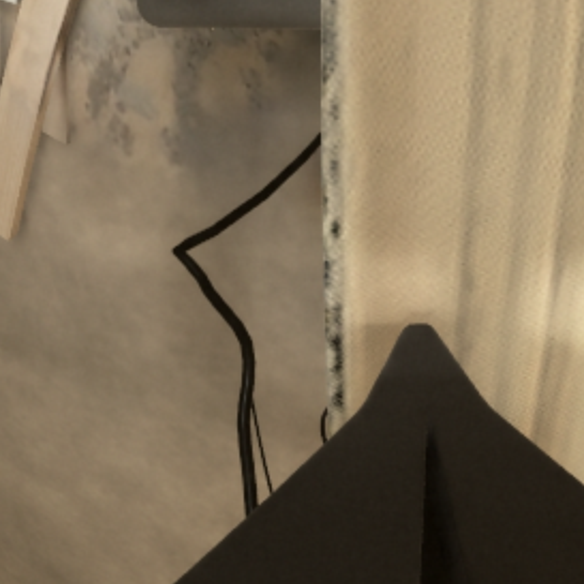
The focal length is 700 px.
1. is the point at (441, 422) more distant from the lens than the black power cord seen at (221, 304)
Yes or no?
No
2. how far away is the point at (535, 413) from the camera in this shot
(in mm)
Maybe 126 mm.
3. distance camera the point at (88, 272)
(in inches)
I'd say 57.4 in.
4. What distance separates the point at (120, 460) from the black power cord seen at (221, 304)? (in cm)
My estimate is 156.7 cm.
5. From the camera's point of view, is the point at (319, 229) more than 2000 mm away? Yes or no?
No
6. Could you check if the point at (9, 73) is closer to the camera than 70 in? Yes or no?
Yes
